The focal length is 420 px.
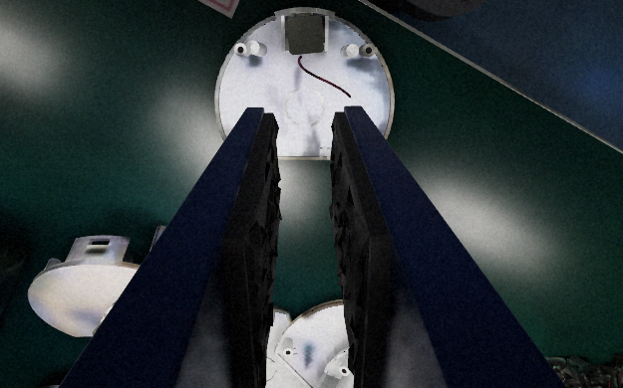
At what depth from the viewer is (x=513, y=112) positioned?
20.4 cm

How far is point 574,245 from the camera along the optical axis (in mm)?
226

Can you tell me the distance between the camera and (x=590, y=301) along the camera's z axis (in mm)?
237

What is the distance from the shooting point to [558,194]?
0.713 ft

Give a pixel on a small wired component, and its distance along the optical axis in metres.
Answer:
[310, 37], 0.178 metres

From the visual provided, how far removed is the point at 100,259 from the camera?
0.18 metres

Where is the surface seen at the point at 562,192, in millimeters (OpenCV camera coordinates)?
(129, -1, 217)

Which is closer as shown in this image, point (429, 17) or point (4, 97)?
point (4, 97)

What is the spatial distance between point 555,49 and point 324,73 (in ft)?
3.15

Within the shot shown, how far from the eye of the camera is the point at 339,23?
0.618ft

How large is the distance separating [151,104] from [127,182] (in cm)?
4.2

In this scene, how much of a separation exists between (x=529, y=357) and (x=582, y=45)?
1140 millimetres

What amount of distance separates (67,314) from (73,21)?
0.464ft

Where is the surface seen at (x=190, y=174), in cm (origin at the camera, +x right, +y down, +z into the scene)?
(-6.0, -1.0, 21.1)

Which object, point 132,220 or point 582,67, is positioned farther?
point 582,67

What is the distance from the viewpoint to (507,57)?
0.94 meters

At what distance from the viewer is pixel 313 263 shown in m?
0.23

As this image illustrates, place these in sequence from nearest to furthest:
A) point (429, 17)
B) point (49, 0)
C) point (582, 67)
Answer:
point (49, 0) → point (429, 17) → point (582, 67)
